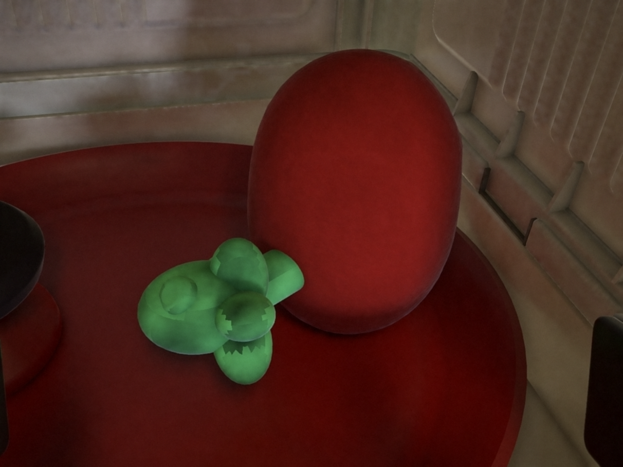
<question>I want to know how far the red ovoid @ 372,176 is from pixel 103,95.</question>
<answer>17.0 centimetres</answer>
<question>I need to know which is nearer the camera, the red ovoid @ 372,176 or pixel 296,361.</question>
<answer>the red ovoid @ 372,176</answer>
<question>So how far away from us is pixel 10,431 in this picture?</question>
<answer>19.7 centimetres</answer>
<question>What's the camera's distance to pixel 231,344?</question>
<answer>18.0 centimetres</answer>
<question>How far into the scene is pixel 328,337, counting from the camera?</question>
<answer>23.6 centimetres</answer>
